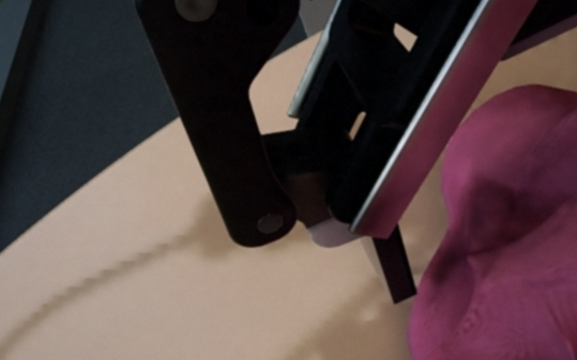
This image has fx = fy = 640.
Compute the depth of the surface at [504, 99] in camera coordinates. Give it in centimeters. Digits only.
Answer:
18.4
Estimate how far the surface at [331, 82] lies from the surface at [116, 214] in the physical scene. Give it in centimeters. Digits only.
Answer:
13.8
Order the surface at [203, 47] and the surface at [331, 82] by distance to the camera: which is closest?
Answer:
surface at [203, 47]
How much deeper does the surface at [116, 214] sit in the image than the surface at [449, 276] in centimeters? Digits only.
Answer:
8.8
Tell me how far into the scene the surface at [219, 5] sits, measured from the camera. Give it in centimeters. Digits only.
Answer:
9.4
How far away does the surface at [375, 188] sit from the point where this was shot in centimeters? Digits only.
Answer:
11.7
